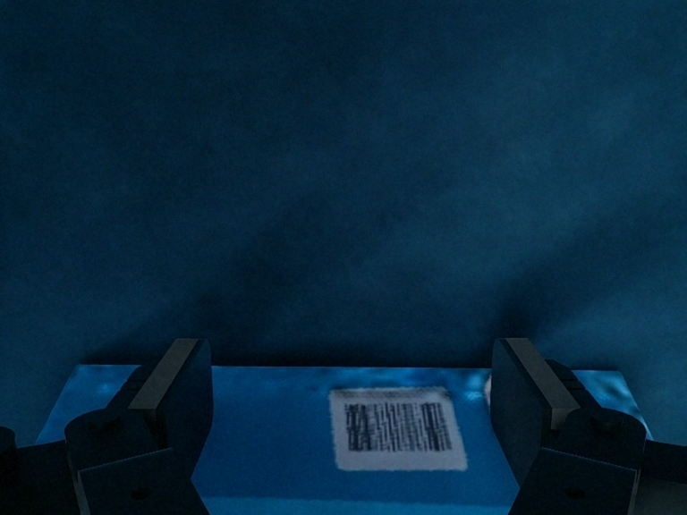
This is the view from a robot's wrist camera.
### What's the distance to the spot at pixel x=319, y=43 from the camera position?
approximately 13.4 cm

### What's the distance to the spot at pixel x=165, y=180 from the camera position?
approximately 15.0 cm

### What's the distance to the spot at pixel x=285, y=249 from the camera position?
approximately 15.8 cm

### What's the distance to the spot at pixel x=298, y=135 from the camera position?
approximately 14.4 cm

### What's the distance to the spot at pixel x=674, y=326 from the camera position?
approximately 16.8 cm

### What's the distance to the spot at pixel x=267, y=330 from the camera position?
approximately 17.0 cm

